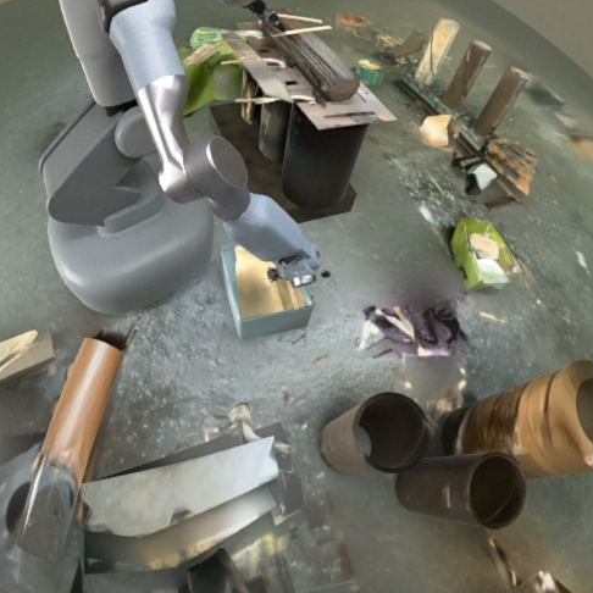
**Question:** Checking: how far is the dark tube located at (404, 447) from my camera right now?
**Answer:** The distance from the camera to the dark tube located at (404, 447) is 85.2 cm.

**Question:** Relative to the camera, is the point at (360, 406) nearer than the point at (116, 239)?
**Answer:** yes

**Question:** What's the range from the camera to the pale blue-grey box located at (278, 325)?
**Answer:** In camera coordinates, the pale blue-grey box located at (278, 325) has a depth of 119.2 cm.

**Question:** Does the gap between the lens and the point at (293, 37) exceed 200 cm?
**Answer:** no

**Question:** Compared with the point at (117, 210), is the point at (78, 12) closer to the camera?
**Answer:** yes

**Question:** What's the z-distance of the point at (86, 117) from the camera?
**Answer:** Measured from the camera, the point at (86, 117) is 84.4 cm away.

